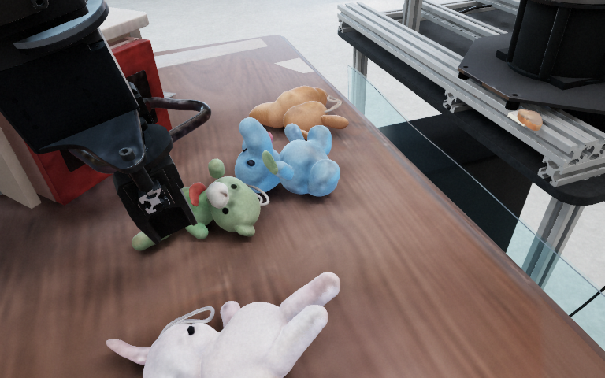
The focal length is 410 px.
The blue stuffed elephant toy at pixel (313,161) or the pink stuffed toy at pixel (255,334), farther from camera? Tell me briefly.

The blue stuffed elephant toy is further.

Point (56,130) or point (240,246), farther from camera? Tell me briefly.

Point (240,246) is further.

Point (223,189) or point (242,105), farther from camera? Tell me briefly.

Point (242,105) is further.

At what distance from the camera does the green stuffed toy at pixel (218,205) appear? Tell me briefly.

I'd estimate 24.5 cm.

